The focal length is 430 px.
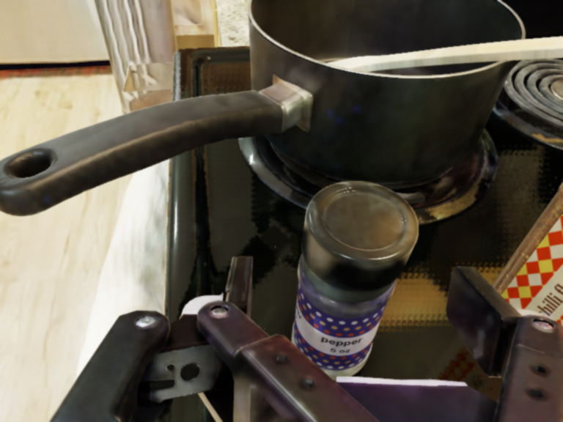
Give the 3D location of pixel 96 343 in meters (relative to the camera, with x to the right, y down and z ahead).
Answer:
(-0.132, 0.095, 0.304)

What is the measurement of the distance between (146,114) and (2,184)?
0.243 feet

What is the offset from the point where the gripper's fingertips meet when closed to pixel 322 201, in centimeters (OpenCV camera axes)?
(-1.0, -3.0, 0.1)

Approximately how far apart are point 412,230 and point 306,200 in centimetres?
16.6

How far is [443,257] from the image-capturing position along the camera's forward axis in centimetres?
29.8

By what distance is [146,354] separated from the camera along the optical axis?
9.9 centimetres

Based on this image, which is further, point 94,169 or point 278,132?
point 278,132

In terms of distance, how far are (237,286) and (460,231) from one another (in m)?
0.232

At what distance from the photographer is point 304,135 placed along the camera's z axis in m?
0.305

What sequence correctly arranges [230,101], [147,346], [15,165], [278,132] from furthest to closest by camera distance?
1. [278,132]
2. [230,101]
3. [15,165]
4. [147,346]

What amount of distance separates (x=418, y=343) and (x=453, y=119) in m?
0.147

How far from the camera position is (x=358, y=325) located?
191 mm

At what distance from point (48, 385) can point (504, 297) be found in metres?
1.208

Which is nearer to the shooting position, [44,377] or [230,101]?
[230,101]

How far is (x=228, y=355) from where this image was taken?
3.91 inches

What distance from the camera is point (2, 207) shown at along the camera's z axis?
0.572ft

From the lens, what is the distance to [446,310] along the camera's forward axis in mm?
165

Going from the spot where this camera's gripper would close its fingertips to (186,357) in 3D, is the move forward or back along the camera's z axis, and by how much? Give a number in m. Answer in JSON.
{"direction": "back", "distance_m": 0.063}

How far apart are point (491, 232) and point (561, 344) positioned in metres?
0.225

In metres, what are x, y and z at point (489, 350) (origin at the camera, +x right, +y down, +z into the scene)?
(0.064, 0.043, 0.132)

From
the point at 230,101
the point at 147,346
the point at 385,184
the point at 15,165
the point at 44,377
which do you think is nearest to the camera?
the point at 147,346

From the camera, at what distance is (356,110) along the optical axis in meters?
0.273

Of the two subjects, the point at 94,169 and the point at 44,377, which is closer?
the point at 94,169

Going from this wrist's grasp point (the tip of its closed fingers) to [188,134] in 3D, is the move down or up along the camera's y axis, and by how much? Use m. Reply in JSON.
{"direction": "up", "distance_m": 0.065}

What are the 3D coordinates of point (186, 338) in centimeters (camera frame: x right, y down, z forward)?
(-2.5, 3.3, 11.2)

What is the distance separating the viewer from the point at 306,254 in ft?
0.567

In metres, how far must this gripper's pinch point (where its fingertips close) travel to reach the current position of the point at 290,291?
0.108
